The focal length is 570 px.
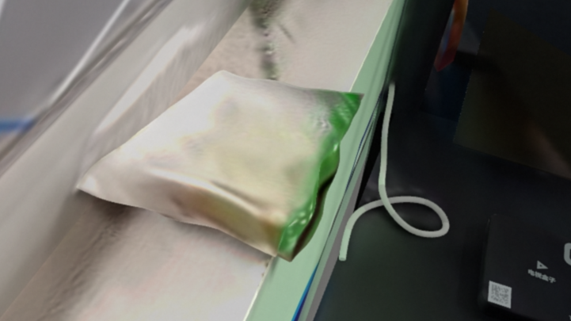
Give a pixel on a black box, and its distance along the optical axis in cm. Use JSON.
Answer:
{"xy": [547, 272], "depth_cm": 56.3}

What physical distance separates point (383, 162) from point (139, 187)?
0.406m

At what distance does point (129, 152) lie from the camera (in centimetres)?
30.5

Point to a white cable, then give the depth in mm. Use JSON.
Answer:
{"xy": [375, 204], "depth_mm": 633}

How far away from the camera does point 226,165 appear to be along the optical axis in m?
0.309

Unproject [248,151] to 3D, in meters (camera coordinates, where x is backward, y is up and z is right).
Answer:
(-0.316, 0.005, -0.021)

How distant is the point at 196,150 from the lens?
0.310m

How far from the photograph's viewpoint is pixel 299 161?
0.320 m

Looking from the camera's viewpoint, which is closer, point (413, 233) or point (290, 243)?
point (290, 243)

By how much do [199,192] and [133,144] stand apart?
46 mm

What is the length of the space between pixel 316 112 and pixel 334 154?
0.033 metres

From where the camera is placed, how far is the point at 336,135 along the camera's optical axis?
343 millimetres

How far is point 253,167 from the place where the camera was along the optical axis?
1.025 feet

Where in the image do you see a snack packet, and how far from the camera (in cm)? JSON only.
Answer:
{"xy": [280, 184], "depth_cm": 30.6}

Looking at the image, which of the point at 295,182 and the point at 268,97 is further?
the point at 268,97

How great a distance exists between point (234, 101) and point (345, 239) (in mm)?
297

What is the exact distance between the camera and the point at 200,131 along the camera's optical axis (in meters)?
0.319

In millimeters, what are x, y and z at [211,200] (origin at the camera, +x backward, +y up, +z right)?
(-303, -21, -39)

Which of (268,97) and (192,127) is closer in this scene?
(192,127)

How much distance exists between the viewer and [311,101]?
1.193 ft
